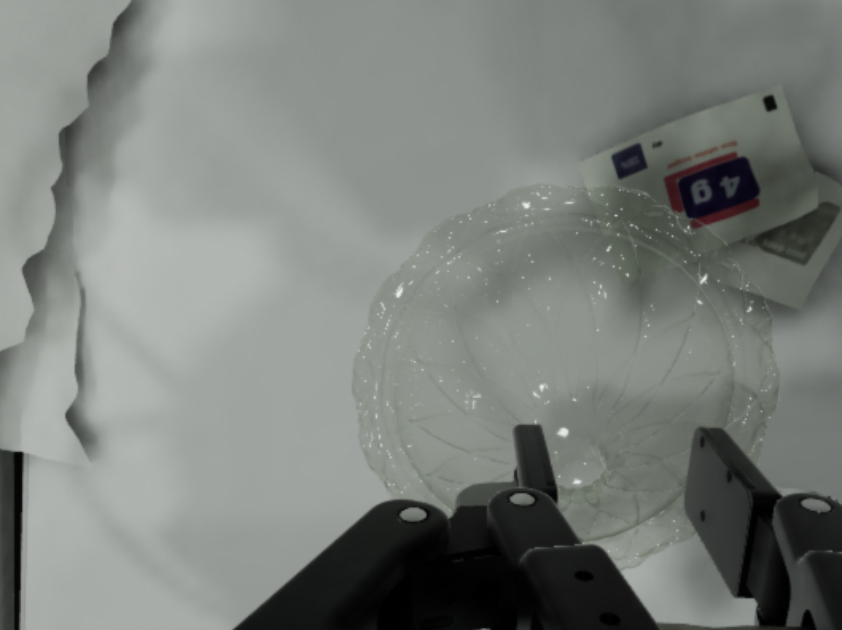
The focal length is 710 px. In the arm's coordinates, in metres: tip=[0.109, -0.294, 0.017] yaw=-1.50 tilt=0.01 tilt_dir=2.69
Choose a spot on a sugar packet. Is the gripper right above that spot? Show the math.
Sugar packet: at (804, 239)
Where the gripper would land: (603, 436)
Error right in the image ~ 0.057 m
Error up in the image ~ 0.045 m
Image right, in the arm's axes = (cos(yaw), sin(yaw)) = (cos(-1.50), sin(-1.50)) = (0.071, -0.997)
Image up, in the arm's axes = (-sin(yaw), cos(yaw)) = (0.997, 0.071)
Move = error right * image right + error up * image up = 0.057 * (0.071, -0.997) + 0.045 * (0.997, 0.071) = (0.049, -0.054) m
New position = tip + move = (0.109, -0.294) + (0.049, -0.054) = (0.158, -0.348) m
Length of the move = sqrt(0.049**2 + (-0.054)**2) = 0.073 m
Lined up (within 0.02 m)? 0.073 >= 0.02, so no
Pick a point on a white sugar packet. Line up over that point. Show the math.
White sugar packet: at (732, 158)
Where the gripper would land: (603, 436)
Error right in the image ~ 0.035 m
Error up in the image ~ 0.067 m
Image right, in the arm's axes = (cos(yaw), sin(yaw)) = (cos(-1.50), sin(-1.50)) = (0.071, -0.997)
Image up, in the arm's axes = (-sin(yaw), cos(yaw)) = (0.997, 0.071)
Move = error right * image right + error up * image up = 0.035 * (0.071, -0.997) + 0.067 * (0.997, 0.071) = (0.069, -0.030) m
New position = tip + move = (0.109, -0.294) + (0.069, -0.030) = (0.178, -0.324) m
Length of the move = sqrt(0.069**2 + (-0.030)**2) = 0.075 m
Lined up before moving (within 0.02 m)? 0.075 >= 0.02, so no
